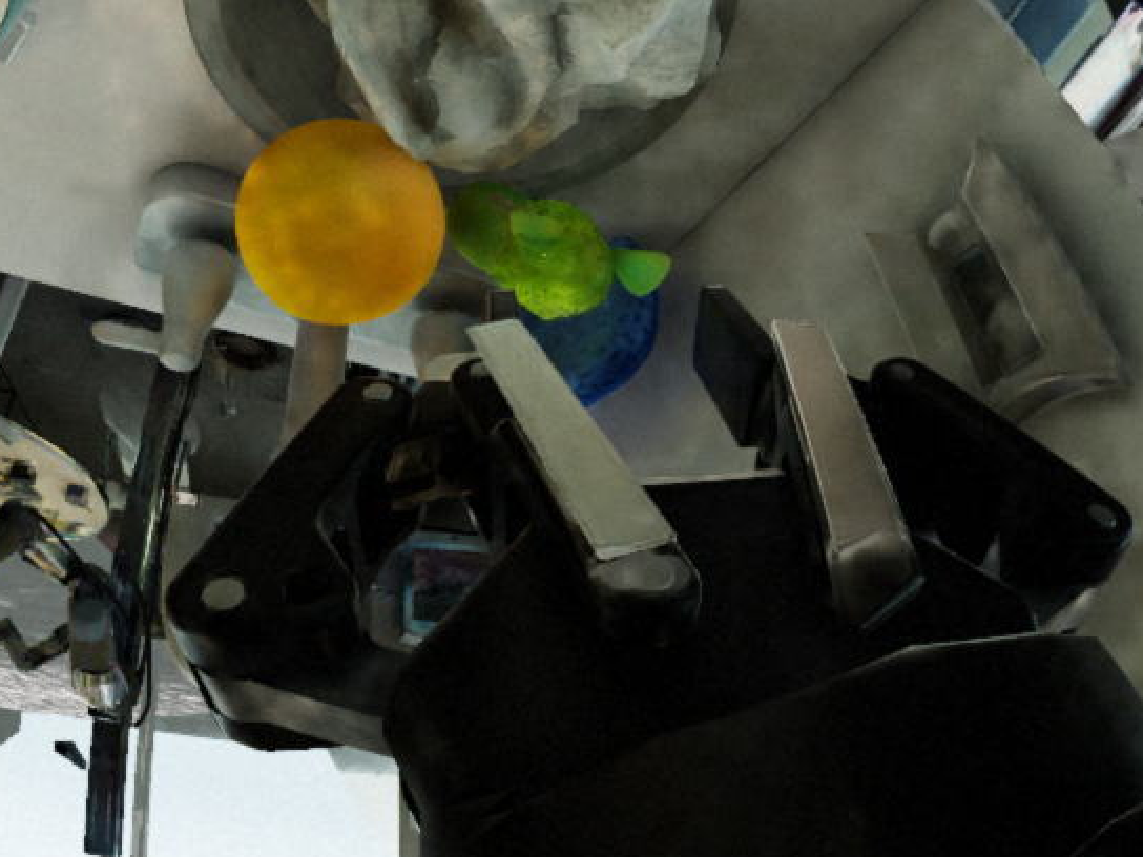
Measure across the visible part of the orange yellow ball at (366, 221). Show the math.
Real span ~ 6.1 cm
Endpoints: (235, 221), (444, 221)
Span in pixels = 444 - 235 = 209 px
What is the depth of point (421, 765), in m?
0.062
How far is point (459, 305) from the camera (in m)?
0.281
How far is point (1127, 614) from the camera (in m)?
0.097
